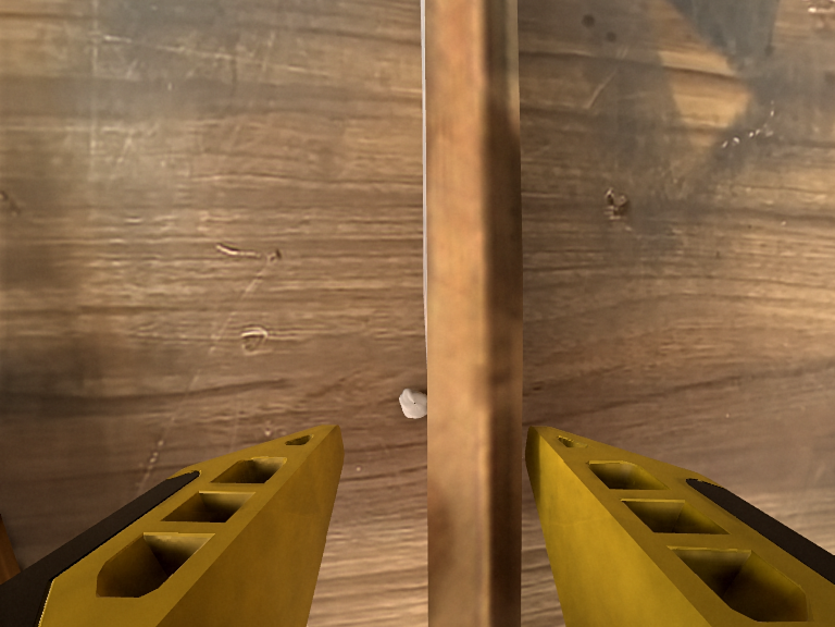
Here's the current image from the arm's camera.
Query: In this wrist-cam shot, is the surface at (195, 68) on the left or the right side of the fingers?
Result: Left.
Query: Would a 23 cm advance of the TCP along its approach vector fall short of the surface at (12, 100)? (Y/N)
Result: N.
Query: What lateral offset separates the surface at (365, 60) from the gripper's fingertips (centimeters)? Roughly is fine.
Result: 4 cm to the left.
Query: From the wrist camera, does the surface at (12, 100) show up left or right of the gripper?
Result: Left.
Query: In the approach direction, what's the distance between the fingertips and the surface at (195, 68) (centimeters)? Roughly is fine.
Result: 12 cm.
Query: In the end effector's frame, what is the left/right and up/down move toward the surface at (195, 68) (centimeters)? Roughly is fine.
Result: 13 cm to the left, then 12 cm up.
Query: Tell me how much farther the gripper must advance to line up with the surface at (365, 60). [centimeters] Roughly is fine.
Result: 14 cm.
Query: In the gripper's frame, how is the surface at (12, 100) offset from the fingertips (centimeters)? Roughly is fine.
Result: 21 cm to the left, then 11 cm up, then 10 cm forward.
